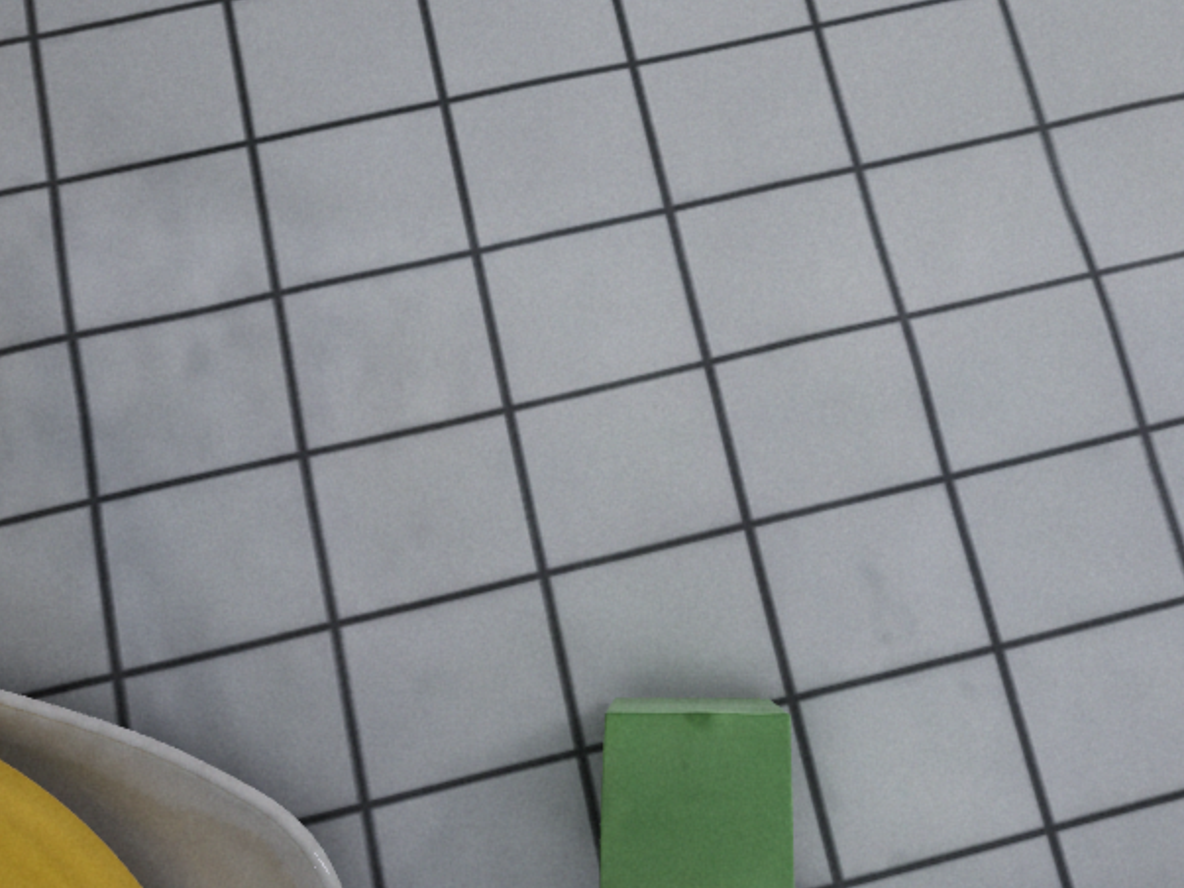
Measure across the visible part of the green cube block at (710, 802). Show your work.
Actual size: about 3.4 cm
Edge pixels: (601, 802), (793, 802)
Apparent size = 793 - 601 = 192 px
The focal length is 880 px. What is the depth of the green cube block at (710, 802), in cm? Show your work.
Distance from the camera = focal length * actual size / apparent size = 880 * 3.4 / 192 = 15.6 cm
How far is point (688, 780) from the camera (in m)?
0.157
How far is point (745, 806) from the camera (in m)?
0.156
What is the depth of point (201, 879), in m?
0.176
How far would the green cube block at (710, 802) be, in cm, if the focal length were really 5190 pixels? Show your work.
Distance from the camera = focal length * actual size / apparent size = 5190 * 3.4 / 192 = 91.9 cm
